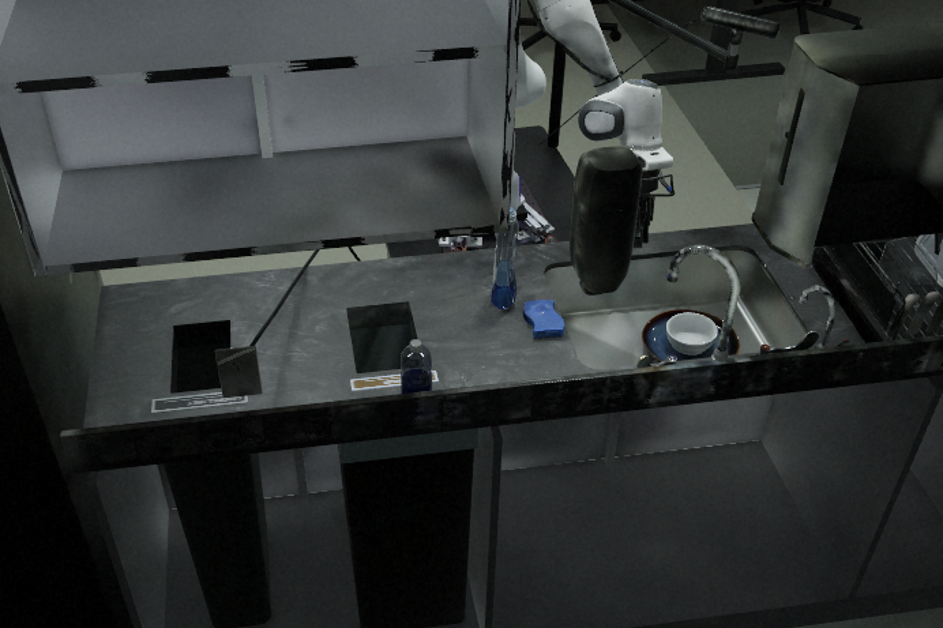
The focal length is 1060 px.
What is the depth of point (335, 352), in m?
2.302
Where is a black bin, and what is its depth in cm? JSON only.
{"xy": [226, 559], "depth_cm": 249.7}
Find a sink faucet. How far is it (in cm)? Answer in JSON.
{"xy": [729, 316], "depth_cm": 210.8}
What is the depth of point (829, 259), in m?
2.514
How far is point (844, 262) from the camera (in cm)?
236.7
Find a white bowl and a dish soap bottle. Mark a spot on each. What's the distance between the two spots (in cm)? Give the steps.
White bowl: at (680, 330), depth ≈ 254.1 cm
Dish soap bottle: at (504, 292), depth ≈ 236.2 cm
Gap across the image ≈ 44.3 cm
Depth gap = 254.1 - 236.2 = 17.9 cm
Straight-line distance = √(gap across the image² + depth gap²) = √(44.3² + 17.9²) = 47.8 cm
